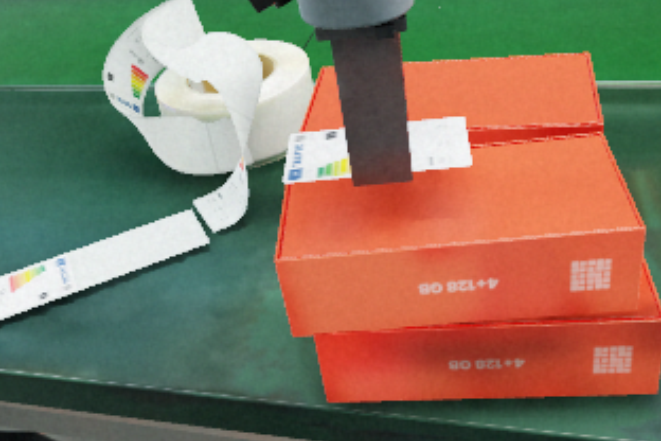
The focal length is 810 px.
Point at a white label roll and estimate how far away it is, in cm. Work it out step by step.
Position in the image: (246, 111)
Endpoints: (153, 8), (274, 161)
Size in pixels = √((274 − 153)² + (161 − 8)²) = 195 px
Actual size ≈ 15.9 cm
Distance from the camera = focal length × actual size ÷ size in pixels = 810 × 15.9 ÷ 195 = 66.0 cm
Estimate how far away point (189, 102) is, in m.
0.68
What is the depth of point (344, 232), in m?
0.42
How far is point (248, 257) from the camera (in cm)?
59.2
